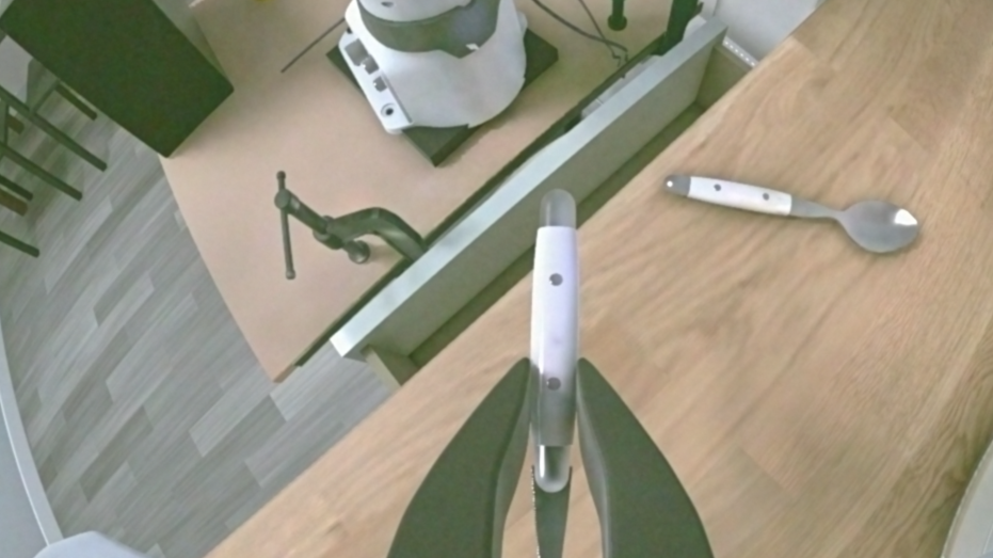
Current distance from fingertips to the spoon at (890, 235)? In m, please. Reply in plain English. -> It's 0.244m.
